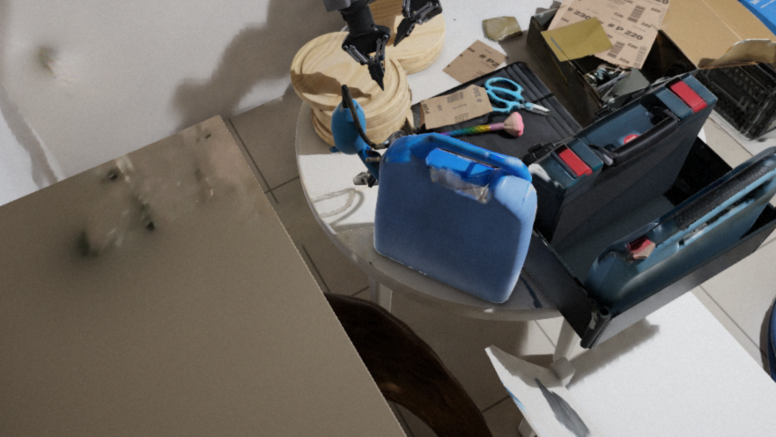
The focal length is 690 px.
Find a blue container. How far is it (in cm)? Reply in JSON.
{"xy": [456, 219], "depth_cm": 107.4}
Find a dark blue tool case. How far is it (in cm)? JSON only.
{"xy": [676, 112], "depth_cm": 110.1}
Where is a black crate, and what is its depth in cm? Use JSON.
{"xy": [729, 106], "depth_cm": 227.2}
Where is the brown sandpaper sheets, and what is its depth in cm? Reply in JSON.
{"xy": [634, 34], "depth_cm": 144.3}
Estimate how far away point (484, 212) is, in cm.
103.1
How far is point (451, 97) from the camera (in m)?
1.414
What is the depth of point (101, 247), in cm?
80.7
